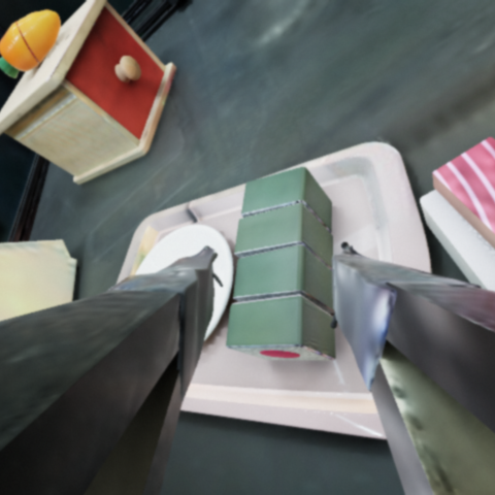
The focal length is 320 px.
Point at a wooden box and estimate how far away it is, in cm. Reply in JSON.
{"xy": [93, 133], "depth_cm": 34.6}
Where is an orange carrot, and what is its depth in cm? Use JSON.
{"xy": [11, 63], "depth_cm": 33.0}
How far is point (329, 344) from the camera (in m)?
0.143
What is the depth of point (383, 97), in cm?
20.2
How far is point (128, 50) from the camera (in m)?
0.362
